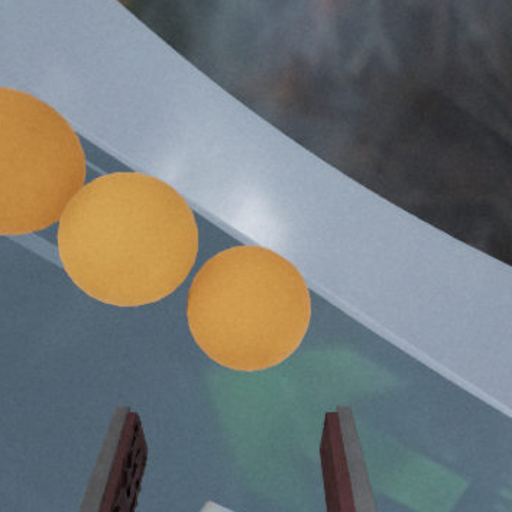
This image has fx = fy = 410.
Query: In this image, how far are the gripper's fingertips from the surface at 230,39? No need to be exact.
Result: 5 inches
Query: Distance from the jaw tips to the orange ball seen at 271,303 along the approach axis? No need to be exact.
Result: 1 inch
Query: How far is the surface at 297,317 beyond where the jaws currently end, along the gripper axis? No need to be exact.
Result: 1 inch
